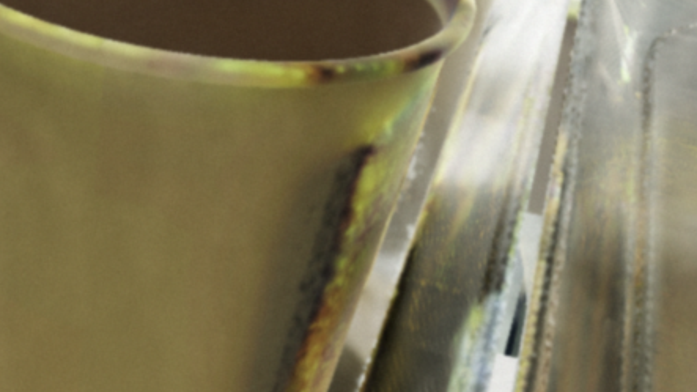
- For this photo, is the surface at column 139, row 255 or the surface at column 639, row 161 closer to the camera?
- The surface at column 139, row 255.
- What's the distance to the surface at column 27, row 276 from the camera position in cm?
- 21.7 cm.
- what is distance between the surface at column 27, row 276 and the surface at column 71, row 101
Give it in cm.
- 3.0 cm.
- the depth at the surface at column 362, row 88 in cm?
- 20.7 cm.
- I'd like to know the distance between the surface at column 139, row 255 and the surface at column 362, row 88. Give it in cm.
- 3.7 cm.
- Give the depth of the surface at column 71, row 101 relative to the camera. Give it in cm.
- 20.0 cm.
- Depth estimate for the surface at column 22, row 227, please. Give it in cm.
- 21.3 cm.
